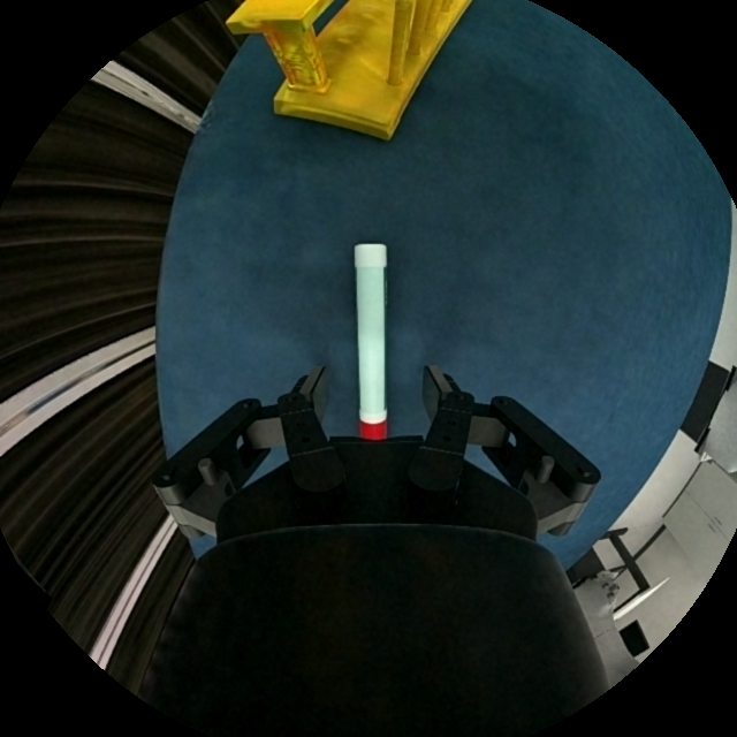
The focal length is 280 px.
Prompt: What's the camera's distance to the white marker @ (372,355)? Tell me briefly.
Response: About 152 millimetres.

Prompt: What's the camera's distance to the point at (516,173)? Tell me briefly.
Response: About 126 millimetres.

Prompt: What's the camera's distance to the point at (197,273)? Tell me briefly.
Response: About 152 millimetres.

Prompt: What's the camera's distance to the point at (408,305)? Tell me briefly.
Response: About 159 millimetres.

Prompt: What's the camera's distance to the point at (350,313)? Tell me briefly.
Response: About 162 millimetres.

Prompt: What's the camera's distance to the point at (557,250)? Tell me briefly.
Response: About 142 millimetres.

